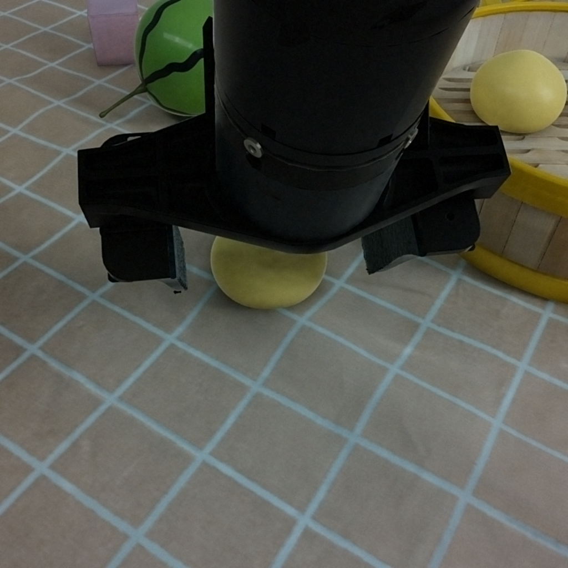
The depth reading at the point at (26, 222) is 34.4 cm.
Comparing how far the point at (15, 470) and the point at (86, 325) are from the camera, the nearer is the point at (15, 470).
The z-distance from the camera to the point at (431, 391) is 27.0 cm.
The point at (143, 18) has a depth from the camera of 38.3 cm.
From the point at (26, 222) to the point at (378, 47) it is 27.7 cm.
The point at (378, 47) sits 11.7 cm from the camera.
